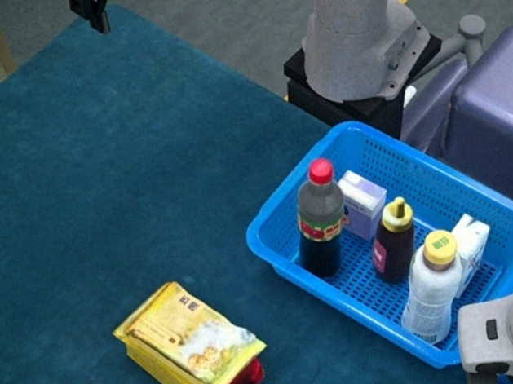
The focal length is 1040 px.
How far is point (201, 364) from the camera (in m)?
1.296
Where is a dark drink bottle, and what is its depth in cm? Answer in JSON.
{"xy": [316, 214], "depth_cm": 132.9}
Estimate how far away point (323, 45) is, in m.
1.578
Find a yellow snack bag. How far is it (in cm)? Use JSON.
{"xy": [216, 360], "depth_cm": 130.0}
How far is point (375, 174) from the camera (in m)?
1.538
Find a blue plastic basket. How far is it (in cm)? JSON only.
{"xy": [347, 147], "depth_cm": 152.6}
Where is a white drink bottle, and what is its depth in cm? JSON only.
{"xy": [423, 311], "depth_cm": 135.3}
